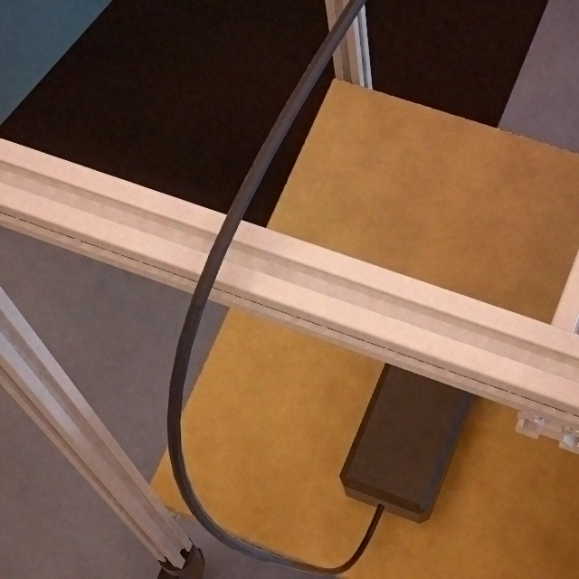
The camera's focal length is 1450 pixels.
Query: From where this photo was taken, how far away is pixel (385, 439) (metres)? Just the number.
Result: 0.912
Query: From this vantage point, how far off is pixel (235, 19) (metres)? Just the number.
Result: 1.283
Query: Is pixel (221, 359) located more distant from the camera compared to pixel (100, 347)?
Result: No.
